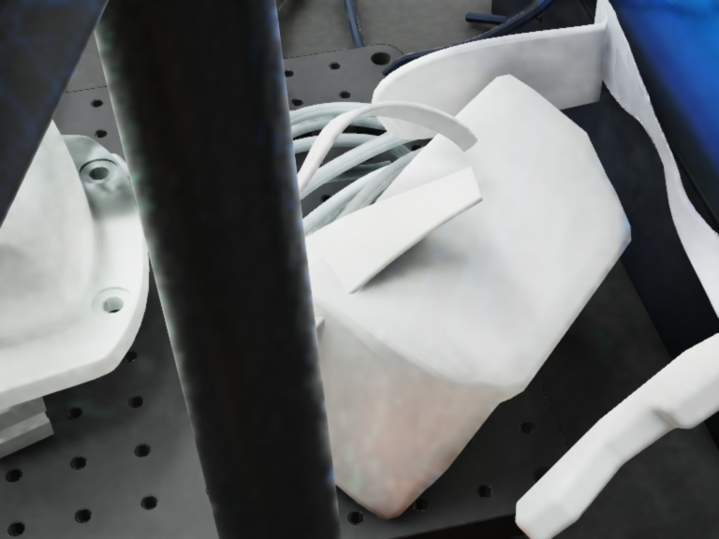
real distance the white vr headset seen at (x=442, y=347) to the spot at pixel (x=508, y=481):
0.09 m
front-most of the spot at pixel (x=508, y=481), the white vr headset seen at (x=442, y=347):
the white vr headset seen at (x=442, y=347)
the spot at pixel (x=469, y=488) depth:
0.50 m
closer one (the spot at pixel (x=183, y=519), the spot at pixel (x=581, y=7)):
the spot at pixel (x=183, y=519)
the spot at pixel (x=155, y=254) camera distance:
0.19 m
